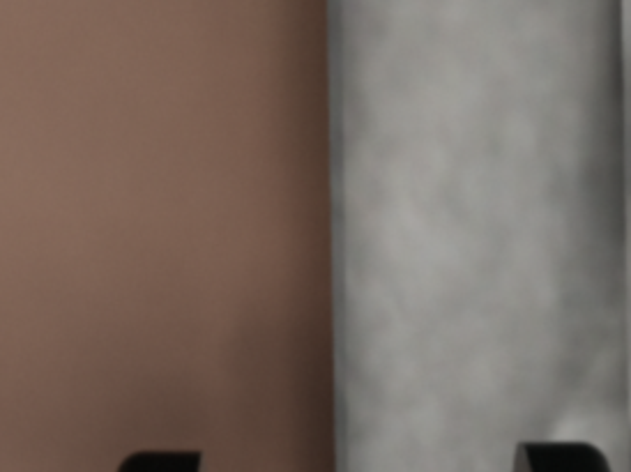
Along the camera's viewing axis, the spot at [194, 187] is 10.9 cm out.
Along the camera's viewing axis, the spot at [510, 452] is 11.7 cm out.
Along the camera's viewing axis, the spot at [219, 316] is 11.6 cm out.
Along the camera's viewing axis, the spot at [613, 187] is 10.3 cm out.
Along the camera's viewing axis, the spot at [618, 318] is 11.0 cm out.
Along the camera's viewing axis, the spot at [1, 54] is 10.3 cm out.
